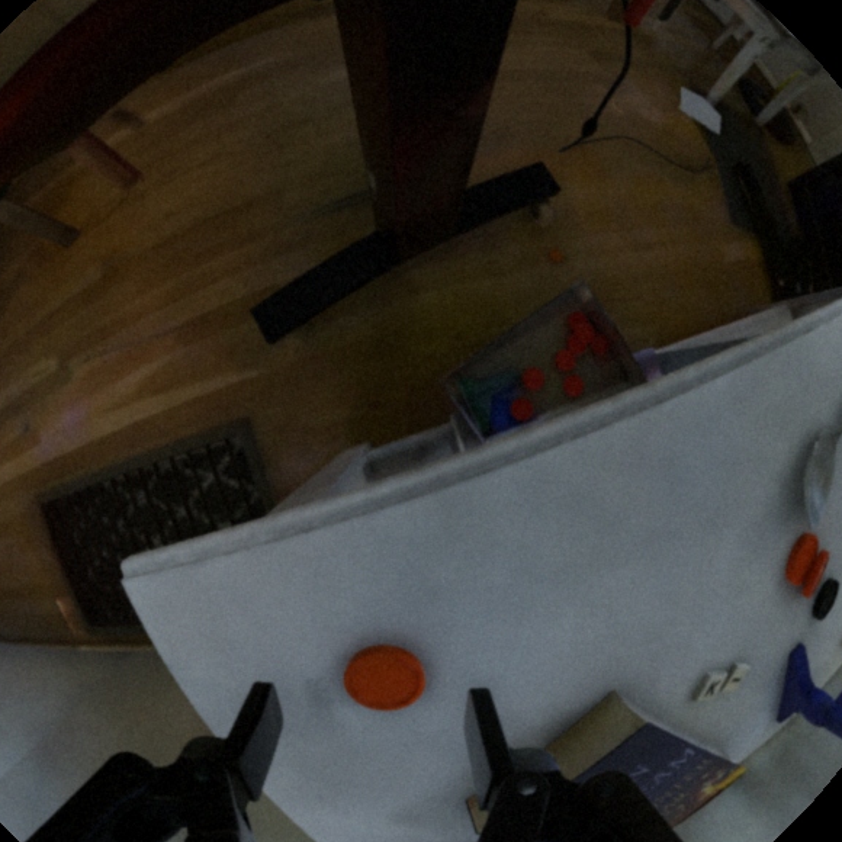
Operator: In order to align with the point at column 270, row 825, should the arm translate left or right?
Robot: Left.
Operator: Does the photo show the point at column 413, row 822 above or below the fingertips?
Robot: Below.
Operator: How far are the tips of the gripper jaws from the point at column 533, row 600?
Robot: 70 millimeters.
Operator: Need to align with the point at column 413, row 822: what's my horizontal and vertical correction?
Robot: Right by 18 millimeters, down by 145 millimeters.
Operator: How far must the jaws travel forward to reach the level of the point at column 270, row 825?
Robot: 131 millimeters.
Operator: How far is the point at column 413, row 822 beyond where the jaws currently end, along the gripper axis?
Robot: 24 millimeters.
